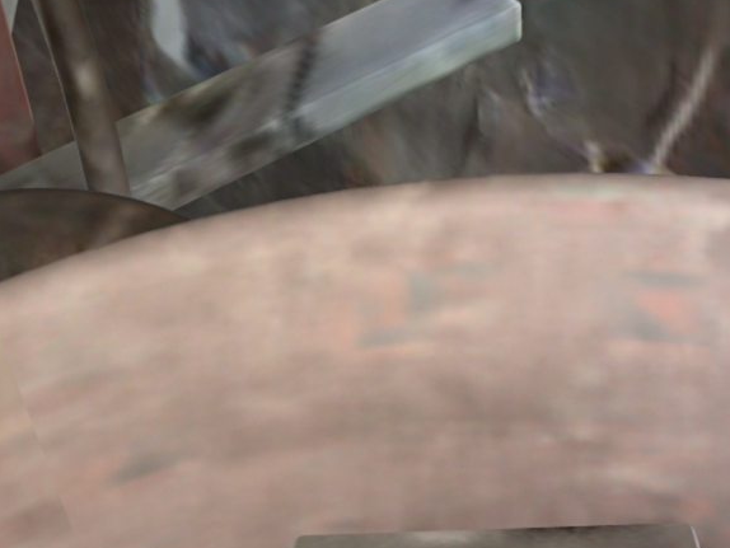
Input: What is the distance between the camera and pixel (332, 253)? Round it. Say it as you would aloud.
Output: twenty-eight centimetres
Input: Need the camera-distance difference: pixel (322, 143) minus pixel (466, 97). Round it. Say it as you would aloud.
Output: thirty-five centimetres
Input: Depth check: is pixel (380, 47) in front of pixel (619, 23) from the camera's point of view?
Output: yep
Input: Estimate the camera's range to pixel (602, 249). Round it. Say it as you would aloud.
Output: twenty-eight centimetres
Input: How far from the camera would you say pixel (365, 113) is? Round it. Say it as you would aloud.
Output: one hundred thirteen centimetres
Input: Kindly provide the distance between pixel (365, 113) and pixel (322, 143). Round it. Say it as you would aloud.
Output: eighty-nine centimetres
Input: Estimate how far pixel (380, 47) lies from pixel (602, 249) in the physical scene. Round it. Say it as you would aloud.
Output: eighty-eight centimetres
